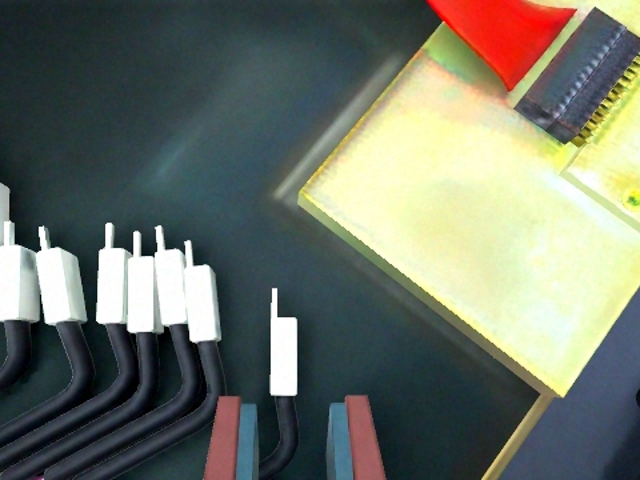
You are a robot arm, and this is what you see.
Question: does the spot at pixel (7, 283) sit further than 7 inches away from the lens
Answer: Nope

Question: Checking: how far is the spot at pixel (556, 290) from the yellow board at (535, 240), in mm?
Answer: 13 millimetres

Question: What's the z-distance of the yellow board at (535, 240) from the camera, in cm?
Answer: 14.1 centimetres

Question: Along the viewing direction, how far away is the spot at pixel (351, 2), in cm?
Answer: 16.5 centimetres

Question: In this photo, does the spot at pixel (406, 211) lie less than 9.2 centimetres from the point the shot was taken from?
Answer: Nope

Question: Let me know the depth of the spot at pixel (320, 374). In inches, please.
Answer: 5.6 inches

